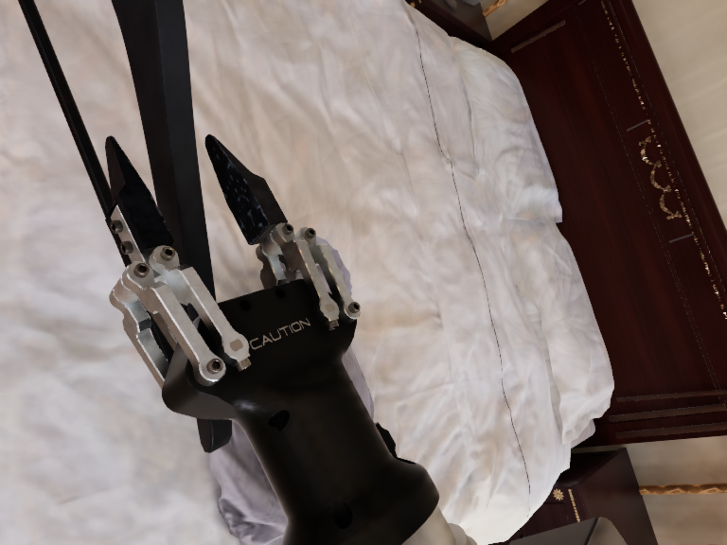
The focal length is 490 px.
**Please determine whether the white pillow at x=500, y=136 is closer to the camera than the point at x=460, y=415. Answer yes or no.**
No.

**What distance is the point at x=113, y=250 from the camera at?**
82.5 cm.

**Estimate the true distance between the point at x=539, y=273 and the white pillow at x=500, y=136.**
60.8 cm.

**please estimate depth for the point at x=539, y=273**
186.4 cm.

**Roughly how far is the point at x=384, y=396 from the point at x=92, y=464 in the actual scene?**
65.0 cm.

**Distance of the point at x=384, y=396 from the lens?**
119.1 cm.

**Please give distance of the point at x=64, y=169 from the point at x=113, y=250.**
15.2 cm.

**From where this photo was taken, how far away is the point at x=133, y=32?**
22.1 cm.

